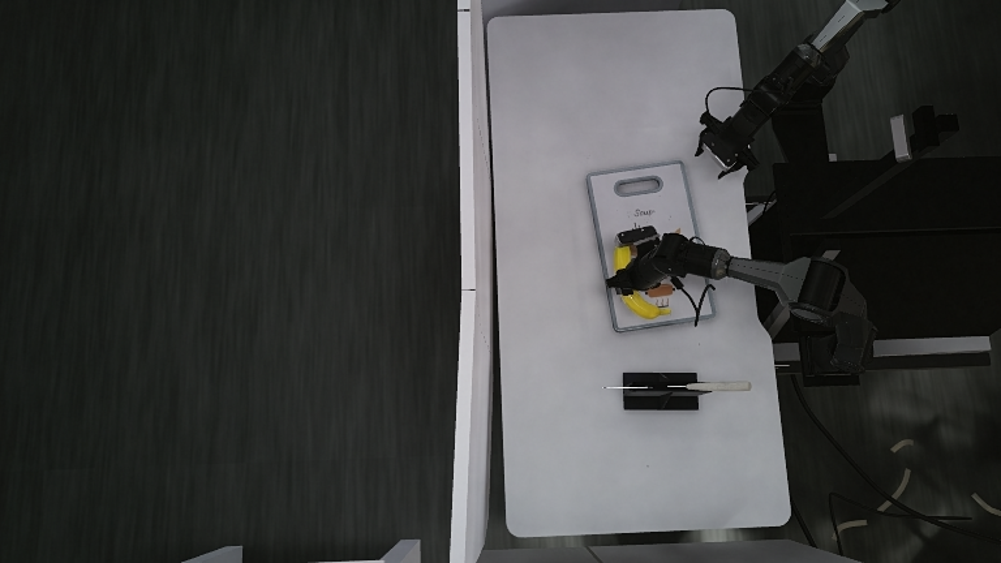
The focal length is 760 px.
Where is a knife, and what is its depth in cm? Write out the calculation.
Pixel: (724, 386)
Endpoints: (668, 386), (752, 386)
Apparent size = 752 - 668 = 84 px
Real size: about 16.0 cm
Depth = focal length * real size / apparent size = 760 * 16.0 / 84 = 144.8 cm
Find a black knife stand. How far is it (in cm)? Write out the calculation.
Pixel: (661, 387)
Endpoints: (667, 372), (667, 410)
Apparent size = 410 - 372 = 38 px
Real size: about 8.0 cm
Depth = focal length * real size / apparent size = 760 * 8.0 / 38 = 160.0 cm
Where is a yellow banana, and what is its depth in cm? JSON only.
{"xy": [651, 312], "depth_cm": 157.0}
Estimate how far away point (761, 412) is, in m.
1.614
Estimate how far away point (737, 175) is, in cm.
172.9
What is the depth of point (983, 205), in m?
1.715
